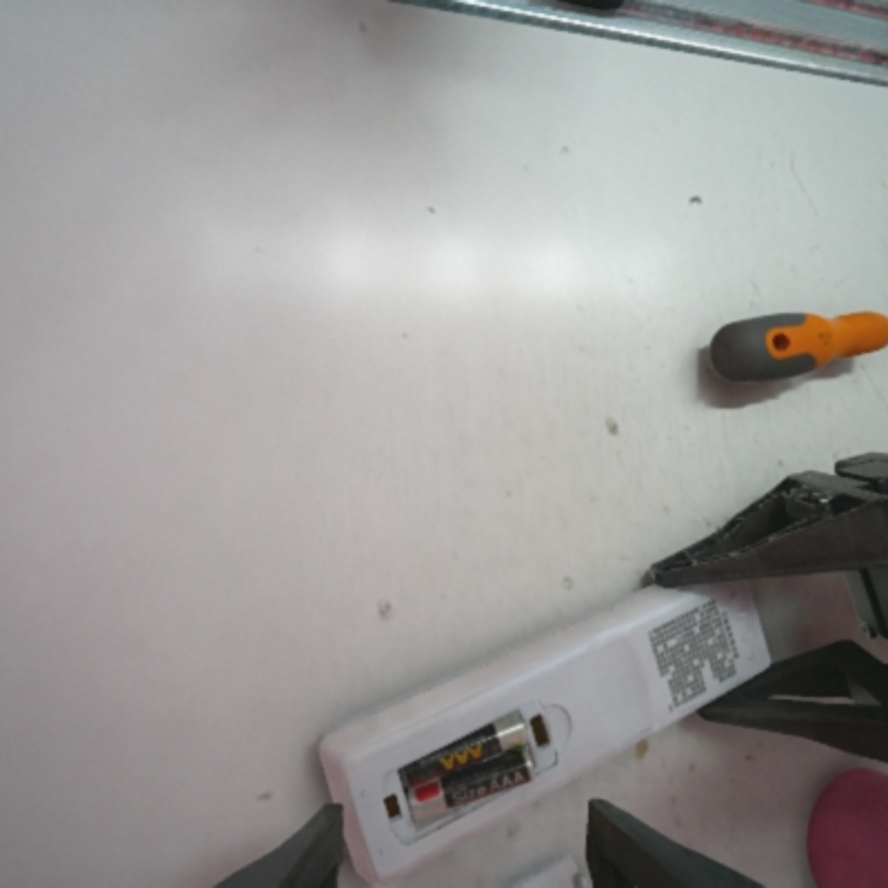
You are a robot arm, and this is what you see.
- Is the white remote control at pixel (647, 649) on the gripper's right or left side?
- right
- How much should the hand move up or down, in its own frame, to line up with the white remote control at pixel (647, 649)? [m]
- up by 0.032 metres
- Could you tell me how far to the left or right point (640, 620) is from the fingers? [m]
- right by 0.071 metres
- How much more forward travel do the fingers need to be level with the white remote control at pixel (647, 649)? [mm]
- 48 millimetres
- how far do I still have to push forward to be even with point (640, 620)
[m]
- 0.049 metres
